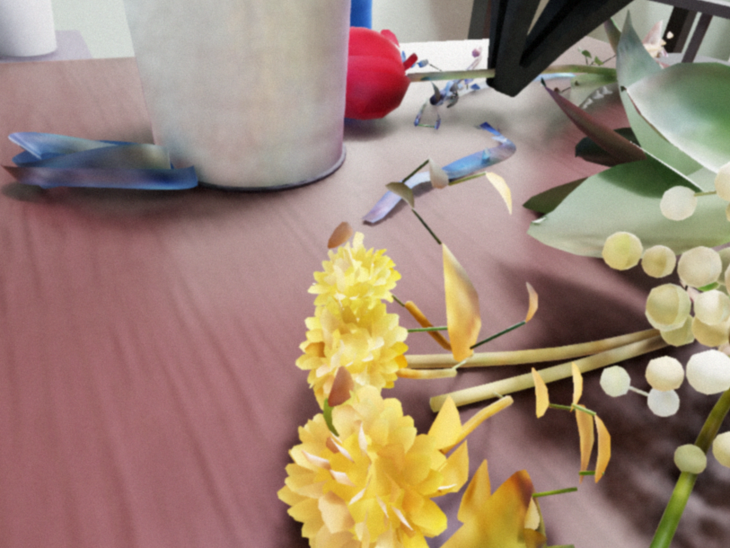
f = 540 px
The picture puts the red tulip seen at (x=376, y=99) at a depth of 24 cm.
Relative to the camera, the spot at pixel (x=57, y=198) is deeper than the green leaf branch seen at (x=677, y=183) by 6 cm.
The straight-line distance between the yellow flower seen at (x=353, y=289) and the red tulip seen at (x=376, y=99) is 15 cm.
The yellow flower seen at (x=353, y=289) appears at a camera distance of 11 cm.
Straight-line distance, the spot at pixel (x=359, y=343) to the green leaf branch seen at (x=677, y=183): 9 cm.
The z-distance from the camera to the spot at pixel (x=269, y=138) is 19 cm.
